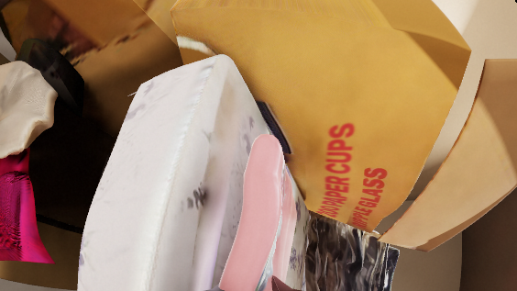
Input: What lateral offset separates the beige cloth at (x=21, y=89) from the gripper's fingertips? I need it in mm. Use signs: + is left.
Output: 383
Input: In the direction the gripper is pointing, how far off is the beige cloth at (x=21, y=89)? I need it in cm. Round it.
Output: 6
